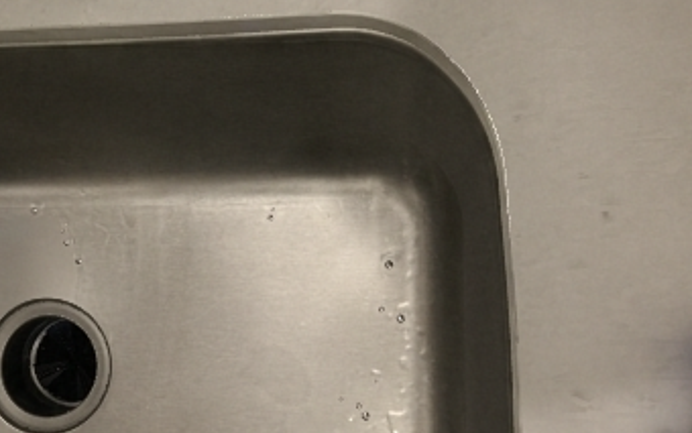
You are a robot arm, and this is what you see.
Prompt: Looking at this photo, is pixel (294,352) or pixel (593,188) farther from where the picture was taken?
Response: Pixel (294,352)

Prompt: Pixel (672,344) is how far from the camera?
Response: 11.5 inches

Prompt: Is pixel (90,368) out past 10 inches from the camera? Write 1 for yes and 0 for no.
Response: 1

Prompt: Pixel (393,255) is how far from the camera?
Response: 21.6 inches

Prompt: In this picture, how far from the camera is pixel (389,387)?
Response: 21.2 inches

